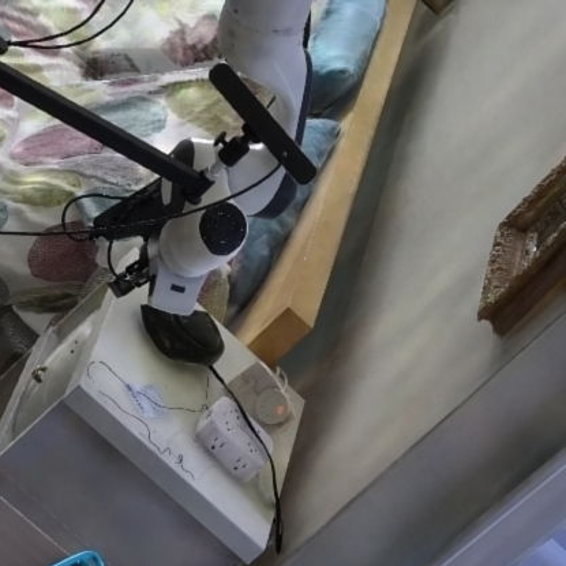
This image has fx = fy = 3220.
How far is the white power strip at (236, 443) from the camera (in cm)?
479.0
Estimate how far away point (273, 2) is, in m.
4.144
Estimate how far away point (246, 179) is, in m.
4.333
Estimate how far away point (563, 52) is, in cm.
540.2
